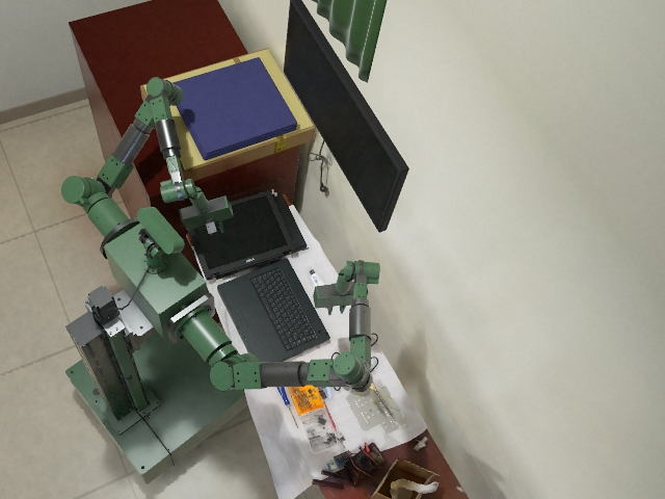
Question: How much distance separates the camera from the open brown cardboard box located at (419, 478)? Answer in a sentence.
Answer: Its depth is about 2.33 m.

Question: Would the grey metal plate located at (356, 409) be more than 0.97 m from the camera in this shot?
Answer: yes

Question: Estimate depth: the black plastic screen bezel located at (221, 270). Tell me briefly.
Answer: Roughly 2.54 m.

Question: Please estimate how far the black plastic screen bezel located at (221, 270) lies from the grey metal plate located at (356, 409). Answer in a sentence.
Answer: The distance is about 0.65 m.

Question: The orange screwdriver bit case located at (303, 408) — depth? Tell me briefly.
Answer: Roughly 2.39 m from the viewpoint.

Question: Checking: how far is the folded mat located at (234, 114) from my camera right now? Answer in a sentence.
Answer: The camera is 2.56 m from the folded mat located at (234, 114).

